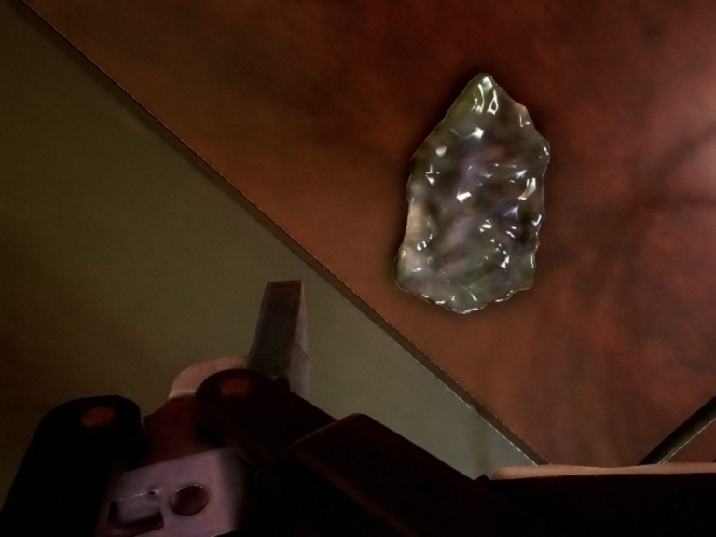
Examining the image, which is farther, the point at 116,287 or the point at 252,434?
the point at 116,287

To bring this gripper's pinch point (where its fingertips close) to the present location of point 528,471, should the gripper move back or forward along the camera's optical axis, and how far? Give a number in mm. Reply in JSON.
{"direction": "back", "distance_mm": 73}

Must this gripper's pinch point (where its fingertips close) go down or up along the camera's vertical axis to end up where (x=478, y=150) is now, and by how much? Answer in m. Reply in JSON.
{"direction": "up", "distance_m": 0.037}

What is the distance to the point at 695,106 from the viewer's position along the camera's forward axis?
22.0cm

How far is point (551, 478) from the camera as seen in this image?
0.098m

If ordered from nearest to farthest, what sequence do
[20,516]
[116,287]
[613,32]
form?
[20,516], [613,32], [116,287]

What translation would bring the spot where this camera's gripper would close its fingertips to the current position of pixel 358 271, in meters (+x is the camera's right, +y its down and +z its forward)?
(-0.032, -0.004, 0.062)

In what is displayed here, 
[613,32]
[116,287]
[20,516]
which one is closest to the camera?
[20,516]

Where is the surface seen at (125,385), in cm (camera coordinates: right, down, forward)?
(-7.2, 3.6, 24.8)

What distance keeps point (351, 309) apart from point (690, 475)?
0.148 m

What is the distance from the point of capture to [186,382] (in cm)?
12.6

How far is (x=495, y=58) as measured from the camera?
21.3cm

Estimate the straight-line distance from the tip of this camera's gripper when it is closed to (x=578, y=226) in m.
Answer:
0.069

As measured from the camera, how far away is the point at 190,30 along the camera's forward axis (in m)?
0.208

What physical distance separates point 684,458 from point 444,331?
0.094 meters

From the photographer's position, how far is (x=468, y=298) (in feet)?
0.763

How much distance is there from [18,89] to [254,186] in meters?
0.067

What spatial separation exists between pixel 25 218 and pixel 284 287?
111 millimetres

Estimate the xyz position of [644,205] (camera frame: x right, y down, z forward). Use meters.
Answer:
(0.082, -0.018, 0.230)

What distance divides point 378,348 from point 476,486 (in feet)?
0.517

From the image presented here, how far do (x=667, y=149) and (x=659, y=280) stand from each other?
0.040 metres

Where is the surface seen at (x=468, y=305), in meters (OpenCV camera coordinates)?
(0.032, 0.011, 0.234)

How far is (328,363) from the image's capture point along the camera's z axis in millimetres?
246

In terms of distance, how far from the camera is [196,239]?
230mm

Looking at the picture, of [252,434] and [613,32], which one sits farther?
[613,32]

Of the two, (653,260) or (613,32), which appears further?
(653,260)

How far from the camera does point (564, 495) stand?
0.095 meters
